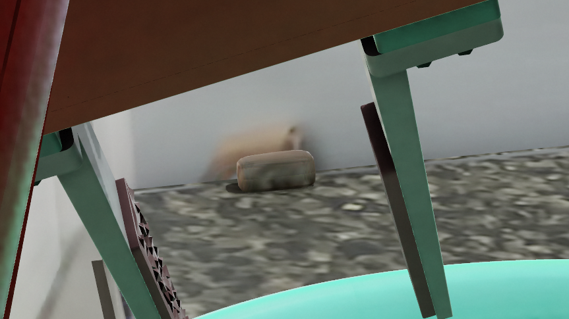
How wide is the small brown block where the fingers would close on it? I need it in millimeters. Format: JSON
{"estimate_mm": 18}

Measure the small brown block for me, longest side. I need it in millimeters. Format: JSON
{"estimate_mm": 36}

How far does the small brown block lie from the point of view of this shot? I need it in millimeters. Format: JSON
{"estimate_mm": 1051}

